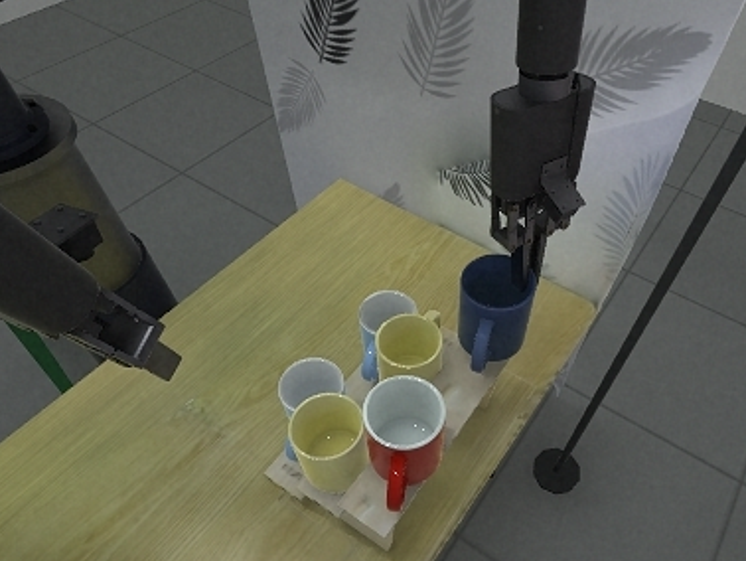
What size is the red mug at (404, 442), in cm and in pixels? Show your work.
Actual span ≈ 12.0 cm
Opposite edges: (404, 375), (404, 491)
Span in pixels = 491 − 375 = 116 px
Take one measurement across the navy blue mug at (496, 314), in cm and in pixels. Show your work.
Actual span ≈ 11.8 cm
Opposite edges: (493, 361), (500, 255)
Span in pixels = √((500 − 493)² + (361 − 255)²) = 106 px
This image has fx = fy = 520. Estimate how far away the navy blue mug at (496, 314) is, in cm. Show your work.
Distance from the camera = focal length × actual span ÷ span in pixels = 520 × 11.8 ÷ 106 = 57.9 cm
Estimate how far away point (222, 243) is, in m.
2.002
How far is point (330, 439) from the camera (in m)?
0.634
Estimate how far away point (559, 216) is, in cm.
45.4
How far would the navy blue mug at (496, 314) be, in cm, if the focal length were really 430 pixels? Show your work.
Distance from the camera = focal length × actual span ÷ span in pixels = 430 × 11.8 ÷ 106 = 47.9 cm
